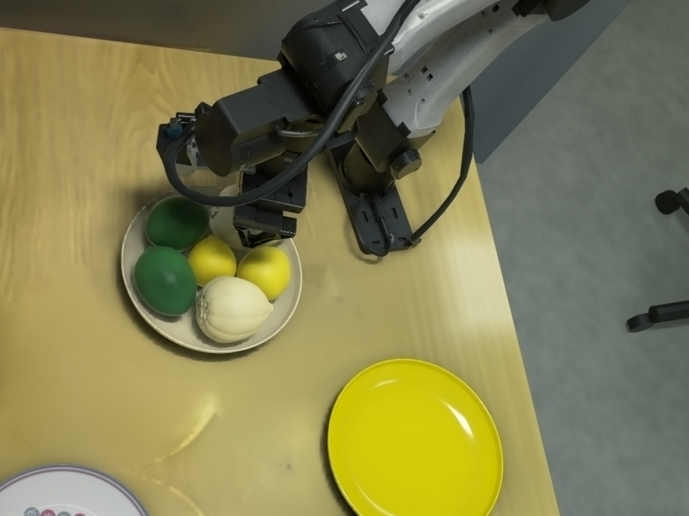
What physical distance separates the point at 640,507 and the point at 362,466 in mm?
1186

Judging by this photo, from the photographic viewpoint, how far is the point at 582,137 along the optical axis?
96.16 inches

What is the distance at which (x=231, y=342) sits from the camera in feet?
3.401

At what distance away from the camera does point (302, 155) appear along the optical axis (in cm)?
77.7

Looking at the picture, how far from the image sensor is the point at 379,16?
2.682ft

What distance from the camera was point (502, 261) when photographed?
7.164ft

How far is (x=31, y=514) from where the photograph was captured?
0.902 meters

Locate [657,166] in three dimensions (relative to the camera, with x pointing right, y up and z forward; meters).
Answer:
(0.780, 0.228, 2.490)

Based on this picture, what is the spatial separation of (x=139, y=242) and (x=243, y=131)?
287 mm

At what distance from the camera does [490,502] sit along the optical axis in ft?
3.453

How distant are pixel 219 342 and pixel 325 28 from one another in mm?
358

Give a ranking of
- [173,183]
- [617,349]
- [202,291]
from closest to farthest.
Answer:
[173,183] < [202,291] < [617,349]

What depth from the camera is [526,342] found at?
6.919ft

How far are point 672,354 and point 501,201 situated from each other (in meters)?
0.513

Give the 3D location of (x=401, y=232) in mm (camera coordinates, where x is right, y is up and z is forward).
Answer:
(67, 31, 1180)

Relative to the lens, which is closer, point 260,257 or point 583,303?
point 260,257

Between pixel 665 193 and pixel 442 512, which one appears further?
pixel 665 193
